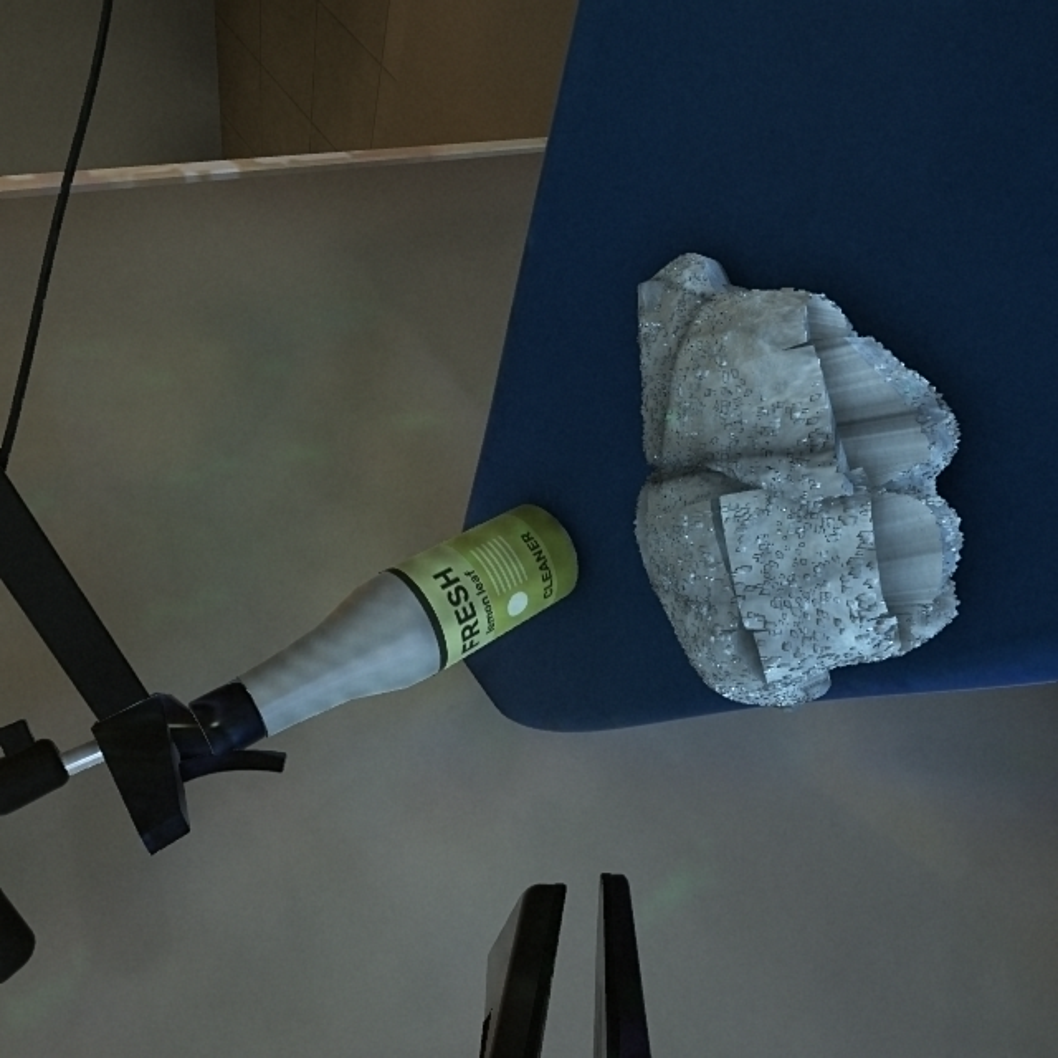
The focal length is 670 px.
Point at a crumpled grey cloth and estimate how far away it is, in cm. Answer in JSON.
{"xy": [769, 506], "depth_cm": 21.4}
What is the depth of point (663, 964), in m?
0.508
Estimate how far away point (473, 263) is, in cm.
92.4
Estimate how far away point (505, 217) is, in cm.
101.3
